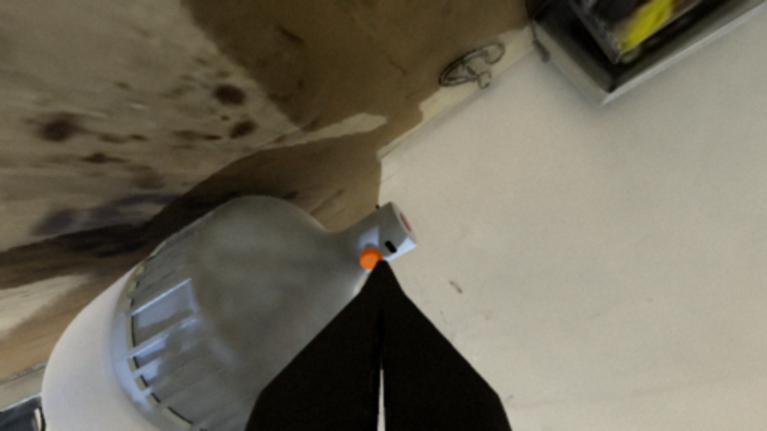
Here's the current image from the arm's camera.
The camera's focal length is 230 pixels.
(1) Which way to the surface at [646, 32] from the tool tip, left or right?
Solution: right
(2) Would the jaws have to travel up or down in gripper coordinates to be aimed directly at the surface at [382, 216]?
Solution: up
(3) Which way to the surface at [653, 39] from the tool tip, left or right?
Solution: right
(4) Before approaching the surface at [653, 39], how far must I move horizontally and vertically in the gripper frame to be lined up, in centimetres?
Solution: right by 10.7 cm; up by 9.5 cm
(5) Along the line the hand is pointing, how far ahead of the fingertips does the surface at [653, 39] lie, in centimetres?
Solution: approx. 2.7 cm
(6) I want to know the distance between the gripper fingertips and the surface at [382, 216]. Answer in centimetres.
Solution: approx. 2.7 cm
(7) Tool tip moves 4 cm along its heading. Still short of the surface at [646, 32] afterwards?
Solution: no
